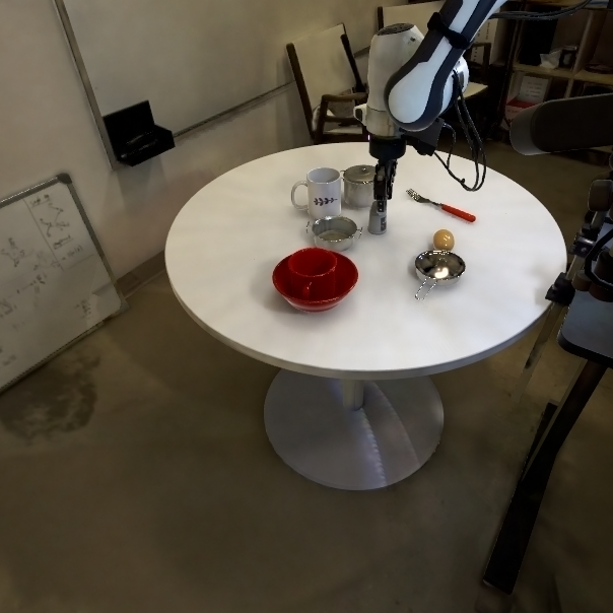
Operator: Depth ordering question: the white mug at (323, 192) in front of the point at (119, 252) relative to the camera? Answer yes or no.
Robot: Yes.
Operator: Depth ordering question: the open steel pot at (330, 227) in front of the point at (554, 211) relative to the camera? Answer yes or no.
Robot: Yes.
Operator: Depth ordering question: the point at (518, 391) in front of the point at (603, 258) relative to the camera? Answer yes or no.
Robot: No.
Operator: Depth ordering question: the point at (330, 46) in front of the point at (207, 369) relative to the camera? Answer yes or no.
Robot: No.
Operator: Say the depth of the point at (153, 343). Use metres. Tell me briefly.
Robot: Its depth is about 1.91 m.
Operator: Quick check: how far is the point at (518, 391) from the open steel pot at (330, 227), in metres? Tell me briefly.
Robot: approx 0.55 m
